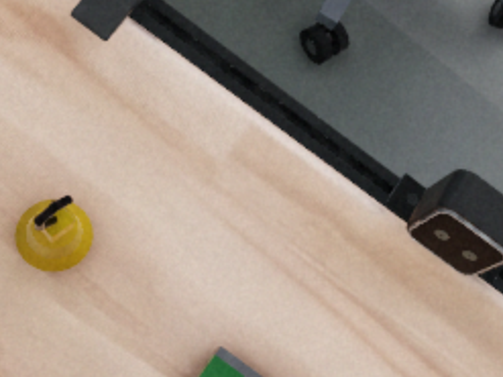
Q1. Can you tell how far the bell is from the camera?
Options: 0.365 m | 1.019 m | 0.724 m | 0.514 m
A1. 0.365 m

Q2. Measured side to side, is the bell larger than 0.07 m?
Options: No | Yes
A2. No

